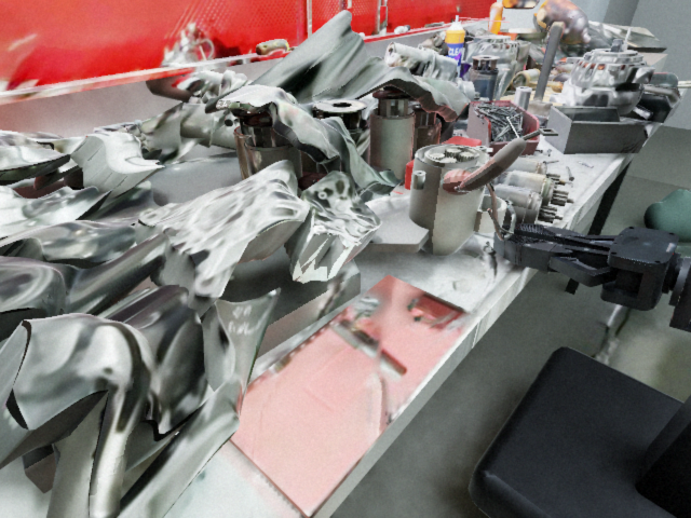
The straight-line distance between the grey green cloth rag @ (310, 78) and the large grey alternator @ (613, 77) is 0.666 metres.
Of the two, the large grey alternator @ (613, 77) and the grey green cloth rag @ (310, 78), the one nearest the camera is the grey green cloth rag.
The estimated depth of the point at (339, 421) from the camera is 0.310 metres.
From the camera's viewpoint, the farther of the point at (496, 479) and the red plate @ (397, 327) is the point at (496, 479).
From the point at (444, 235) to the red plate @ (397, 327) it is 0.140 metres.
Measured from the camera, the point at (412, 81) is 0.579 metres away.
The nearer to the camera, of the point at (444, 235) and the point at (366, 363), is the point at (366, 363).
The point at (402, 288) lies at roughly 0.445 metres from the camera.
